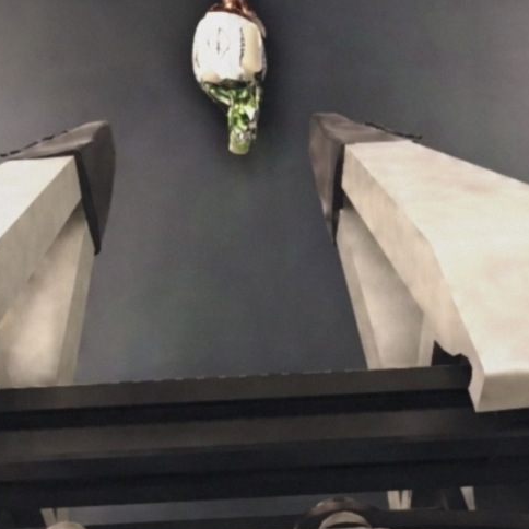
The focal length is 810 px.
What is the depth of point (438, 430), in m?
0.085
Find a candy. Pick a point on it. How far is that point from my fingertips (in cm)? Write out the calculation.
Where the fingertips would meet: pixel (214, 173), depth ≈ 16.3 cm
Candy: pixel (237, 11), depth ≈ 24.0 cm
Ahead = object depth − fingertip depth = 24.0 − 16.3 = 7.7 cm
Right of the fingertips ≈ 0.5 cm
Down from the fingertips ≈ -5.0 cm
Straight-line distance = √(ahead² + right² + down²) = √(7.7² + 0.5² + (-5.0)²) = 9.2 cm
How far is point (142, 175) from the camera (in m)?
0.233
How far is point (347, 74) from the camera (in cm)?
24.5
